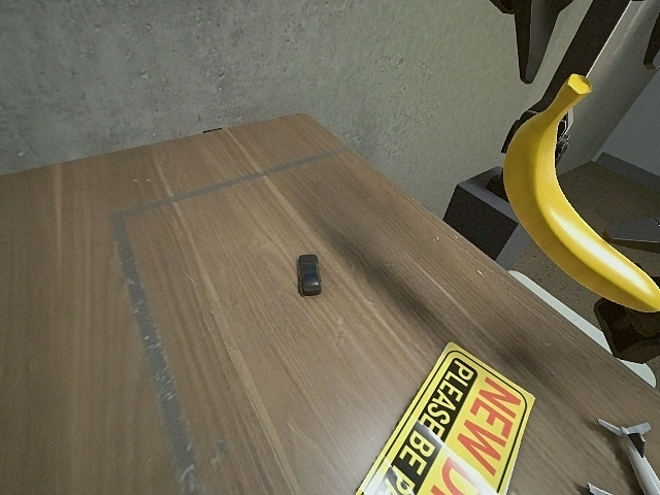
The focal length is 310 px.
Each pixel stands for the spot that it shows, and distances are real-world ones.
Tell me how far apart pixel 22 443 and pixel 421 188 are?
1392 mm

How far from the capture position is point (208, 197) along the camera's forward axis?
565 mm

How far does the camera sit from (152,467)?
11.28 inches

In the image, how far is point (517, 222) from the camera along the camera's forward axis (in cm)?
55.8

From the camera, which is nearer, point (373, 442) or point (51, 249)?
point (373, 442)

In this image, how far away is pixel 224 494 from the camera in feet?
0.904

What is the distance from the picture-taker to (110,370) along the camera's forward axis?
345 millimetres

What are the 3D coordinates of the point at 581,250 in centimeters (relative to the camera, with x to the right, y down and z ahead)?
(18.5, 0.2, 23.0)

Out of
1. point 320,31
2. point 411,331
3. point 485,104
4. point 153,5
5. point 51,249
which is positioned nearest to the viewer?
point 411,331

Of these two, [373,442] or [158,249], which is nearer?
[373,442]

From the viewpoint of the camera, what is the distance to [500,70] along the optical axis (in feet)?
3.852

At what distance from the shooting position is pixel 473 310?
421mm

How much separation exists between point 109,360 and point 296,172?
435 mm

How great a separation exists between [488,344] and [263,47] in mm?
726

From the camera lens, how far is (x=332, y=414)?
0.325 m

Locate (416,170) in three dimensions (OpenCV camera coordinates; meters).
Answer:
(0.358, -0.320, 1.300)

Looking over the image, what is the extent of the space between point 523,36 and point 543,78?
1.523 meters

